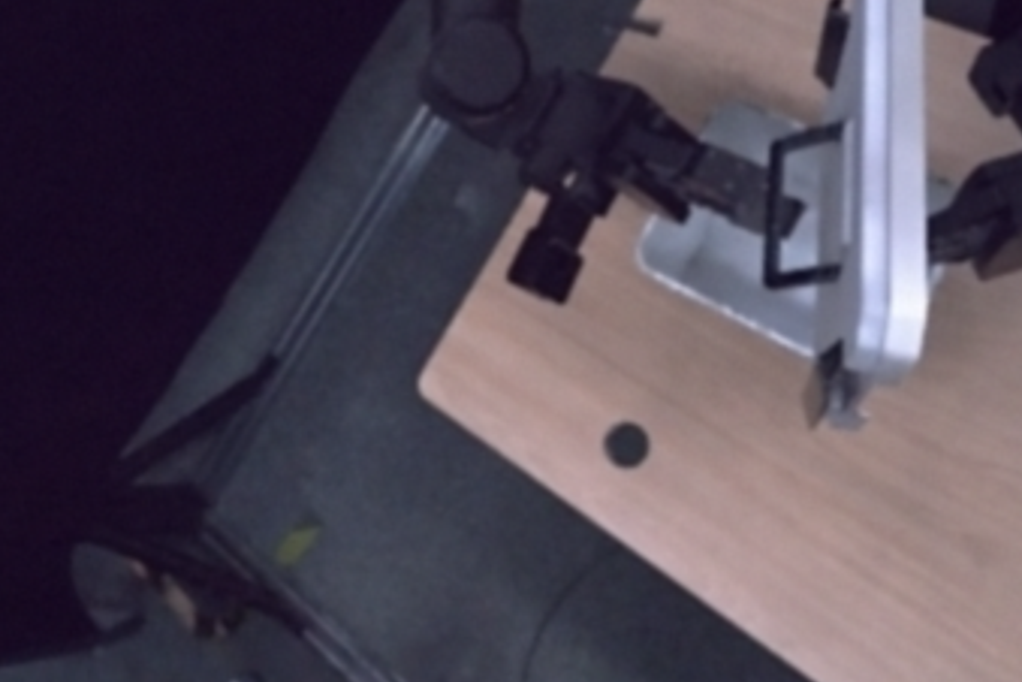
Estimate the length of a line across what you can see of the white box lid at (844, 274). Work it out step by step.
Real span ~ 24.6 cm
Opposite edges: (844, 12), (844, 428)
Span in the image = 428 - 12 = 416 px
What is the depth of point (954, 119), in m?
0.816
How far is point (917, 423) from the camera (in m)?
0.785
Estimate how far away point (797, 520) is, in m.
0.812
